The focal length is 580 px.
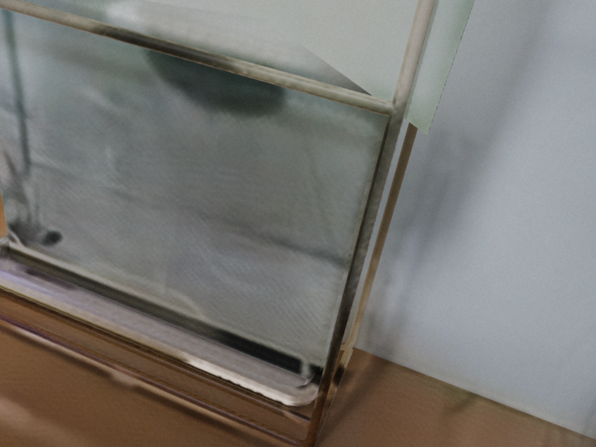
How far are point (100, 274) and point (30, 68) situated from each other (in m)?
0.12

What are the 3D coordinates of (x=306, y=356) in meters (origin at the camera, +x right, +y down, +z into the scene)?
(0.004, 0.069, 0.301)

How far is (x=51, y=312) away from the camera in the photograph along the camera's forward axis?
0.32 metres

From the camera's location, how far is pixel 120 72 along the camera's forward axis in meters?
0.25

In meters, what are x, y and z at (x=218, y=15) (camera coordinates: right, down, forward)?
(-0.034, -0.089, 0.250)

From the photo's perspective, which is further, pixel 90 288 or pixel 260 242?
pixel 90 288

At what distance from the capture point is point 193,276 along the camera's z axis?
0.30 metres

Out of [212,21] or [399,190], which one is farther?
[399,190]

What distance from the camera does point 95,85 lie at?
0.858 ft

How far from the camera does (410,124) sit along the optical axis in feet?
0.89

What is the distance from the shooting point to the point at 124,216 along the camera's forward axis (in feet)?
0.97

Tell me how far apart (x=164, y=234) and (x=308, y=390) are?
107 mm

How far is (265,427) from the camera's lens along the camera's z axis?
302 millimetres

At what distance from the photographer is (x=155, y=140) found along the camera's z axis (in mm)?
265

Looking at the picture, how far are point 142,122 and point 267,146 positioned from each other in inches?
2.43

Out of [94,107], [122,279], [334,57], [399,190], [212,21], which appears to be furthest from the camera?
[122,279]

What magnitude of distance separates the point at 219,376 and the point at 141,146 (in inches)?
4.89

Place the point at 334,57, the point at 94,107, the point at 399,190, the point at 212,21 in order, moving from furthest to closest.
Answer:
the point at 399,190
the point at 94,107
the point at 212,21
the point at 334,57

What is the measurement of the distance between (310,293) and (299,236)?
0.103 feet

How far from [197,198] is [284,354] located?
0.10m

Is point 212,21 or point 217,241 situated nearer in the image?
point 212,21

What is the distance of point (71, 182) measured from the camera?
0.30 m

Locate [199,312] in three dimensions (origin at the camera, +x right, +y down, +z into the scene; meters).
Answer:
(-0.053, 0.048, 0.313)
